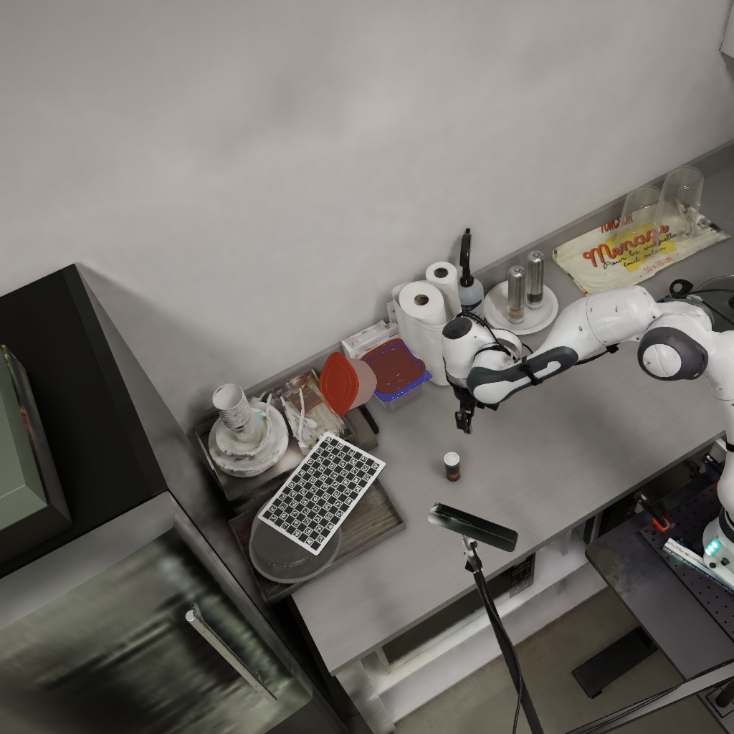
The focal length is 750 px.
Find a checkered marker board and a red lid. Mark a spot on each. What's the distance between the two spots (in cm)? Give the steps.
Checkered marker board: pixel (310, 493), depth ≈ 195.3 cm
Red lid: pixel (403, 368), depth ≈ 217.1 cm
Difference across the image ≈ 41.1 cm
Depth difference = 217.1 - 195.3 = 21.8 cm
Distance = √(difference across the image² + depth difference²) = √(41.1² + 21.8²) = 46.5 cm
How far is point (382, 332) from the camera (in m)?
2.219
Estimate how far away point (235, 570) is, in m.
1.606
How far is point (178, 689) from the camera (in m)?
1.538
